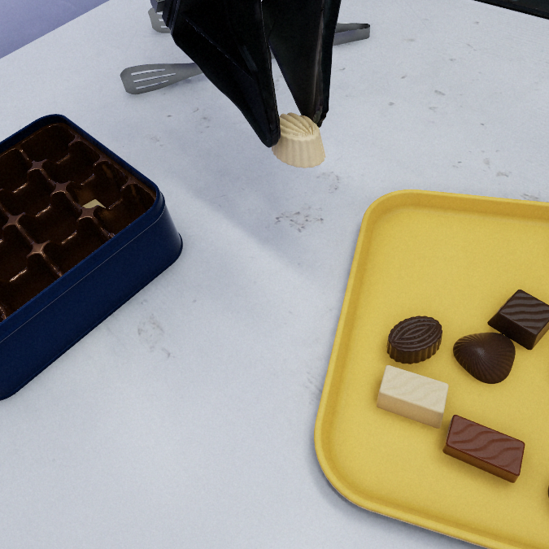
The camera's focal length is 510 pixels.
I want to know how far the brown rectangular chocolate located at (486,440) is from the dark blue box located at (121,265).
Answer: 24.6 cm
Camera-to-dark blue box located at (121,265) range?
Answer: 35.8 cm
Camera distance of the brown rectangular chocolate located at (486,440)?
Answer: 28.1 cm
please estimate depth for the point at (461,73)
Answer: 48.3 cm
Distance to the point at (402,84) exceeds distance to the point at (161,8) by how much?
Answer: 24.0 cm
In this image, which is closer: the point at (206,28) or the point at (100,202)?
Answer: the point at (206,28)
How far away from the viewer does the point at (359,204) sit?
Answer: 40.8 cm
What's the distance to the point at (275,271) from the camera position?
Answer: 38.2 cm
